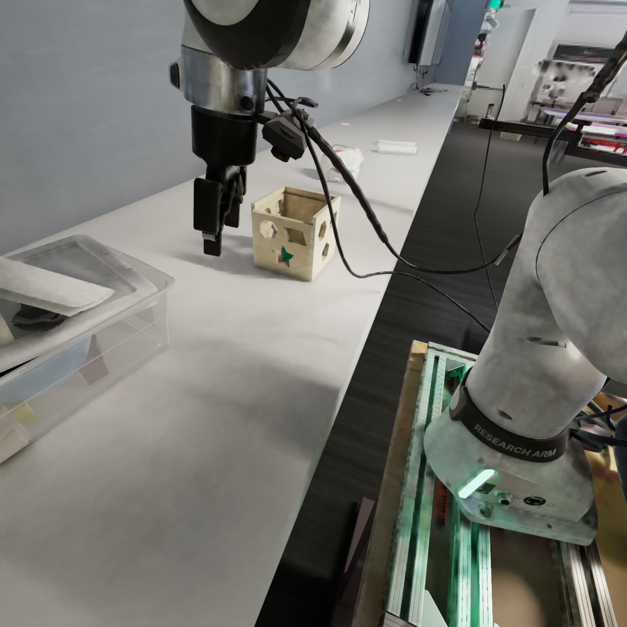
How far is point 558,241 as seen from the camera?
26.0 cm

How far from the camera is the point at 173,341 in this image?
52.1 cm

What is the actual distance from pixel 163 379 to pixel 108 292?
5.56 inches

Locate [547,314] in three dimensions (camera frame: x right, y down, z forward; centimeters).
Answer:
(23.8, 0.1, 32.7)

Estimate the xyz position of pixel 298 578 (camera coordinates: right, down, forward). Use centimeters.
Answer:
(-5.4, 93.2, 113.3)

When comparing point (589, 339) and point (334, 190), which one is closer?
point (589, 339)

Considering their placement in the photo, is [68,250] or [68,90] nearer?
[68,250]

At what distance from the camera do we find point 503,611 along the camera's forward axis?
1.267ft

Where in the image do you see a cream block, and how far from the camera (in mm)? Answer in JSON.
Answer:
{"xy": [16, 440], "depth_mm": 359}

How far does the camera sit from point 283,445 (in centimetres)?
39.8

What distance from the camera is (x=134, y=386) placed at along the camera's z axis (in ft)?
1.47

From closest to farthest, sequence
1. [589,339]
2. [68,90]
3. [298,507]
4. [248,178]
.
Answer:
1. [589,339]
2. [298,507]
3. [68,90]
4. [248,178]

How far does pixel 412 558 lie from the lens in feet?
1.31

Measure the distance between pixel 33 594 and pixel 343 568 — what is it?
1170 millimetres

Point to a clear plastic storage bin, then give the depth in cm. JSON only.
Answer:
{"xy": [27, 404], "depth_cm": 35.2}

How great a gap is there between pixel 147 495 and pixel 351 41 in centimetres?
49.1

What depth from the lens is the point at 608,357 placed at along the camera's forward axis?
0.21m

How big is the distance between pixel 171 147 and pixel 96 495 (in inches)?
39.76

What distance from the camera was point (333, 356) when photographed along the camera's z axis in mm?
520

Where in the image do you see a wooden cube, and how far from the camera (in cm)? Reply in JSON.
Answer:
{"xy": [309, 226], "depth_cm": 60.9}
